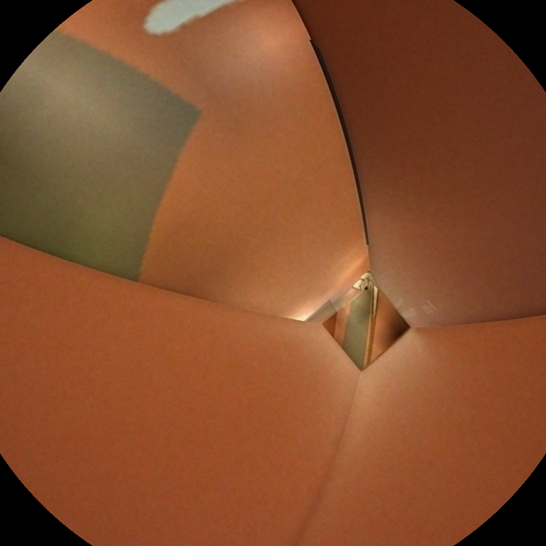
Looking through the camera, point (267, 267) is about 0.067 m away.
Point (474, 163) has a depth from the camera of 0.019 m.
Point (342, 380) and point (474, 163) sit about 0.113 m from each other.
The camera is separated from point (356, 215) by 0.074 m.
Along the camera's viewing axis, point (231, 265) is 0.056 m out.
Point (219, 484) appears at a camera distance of 0.021 m.
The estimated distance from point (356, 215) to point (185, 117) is 0.064 m.
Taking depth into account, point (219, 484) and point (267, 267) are 0.056 m apart.
